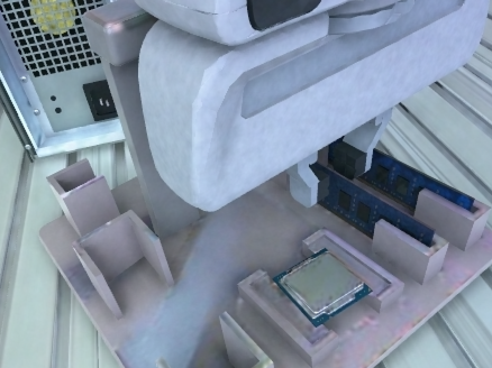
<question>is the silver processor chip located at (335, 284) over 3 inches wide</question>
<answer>no</answer>
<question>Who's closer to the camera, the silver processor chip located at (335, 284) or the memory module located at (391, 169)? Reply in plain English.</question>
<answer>The silver processor chip, I think.</answer>
